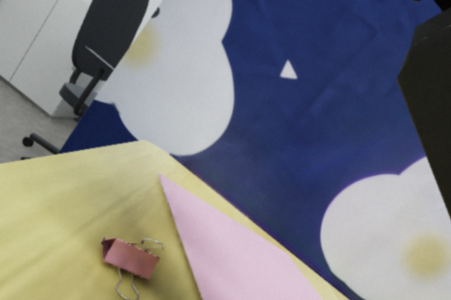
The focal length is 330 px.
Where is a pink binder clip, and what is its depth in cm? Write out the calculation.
Location: (116, 248)
Endpoints: (103, 249), (150, 275)
Apparent size = √((150 − 103)² + (275 − 249)²) = 54 px
True size ≈ 2.6 cm
Depth = focal length × true size / apparent size = 330 × 2.6 / 54 = 15.9 cm
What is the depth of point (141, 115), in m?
0.46
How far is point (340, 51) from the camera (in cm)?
41.4
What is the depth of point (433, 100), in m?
0.07
